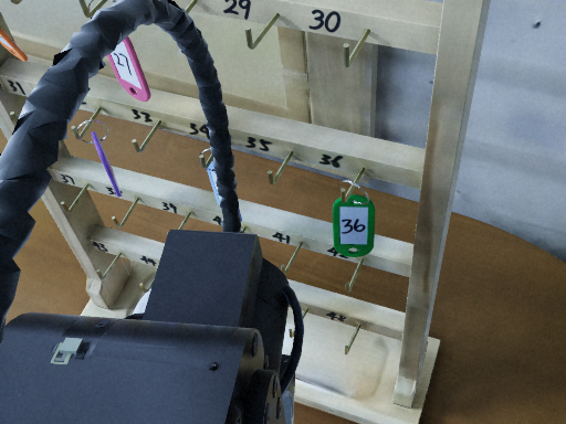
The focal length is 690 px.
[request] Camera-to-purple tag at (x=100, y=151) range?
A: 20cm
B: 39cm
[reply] B
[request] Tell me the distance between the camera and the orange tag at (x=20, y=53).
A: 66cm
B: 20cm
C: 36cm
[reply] C
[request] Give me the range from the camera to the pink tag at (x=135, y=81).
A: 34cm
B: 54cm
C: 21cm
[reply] A
